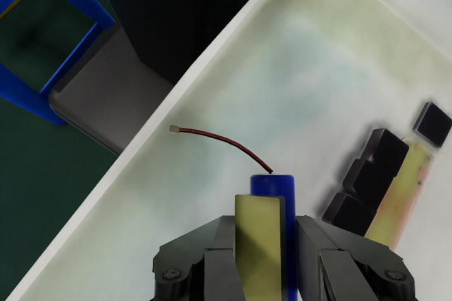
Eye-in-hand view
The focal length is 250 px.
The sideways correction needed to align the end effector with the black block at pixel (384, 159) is 8.4 cm to the right.
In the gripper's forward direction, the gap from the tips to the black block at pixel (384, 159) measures 5.4 cm.
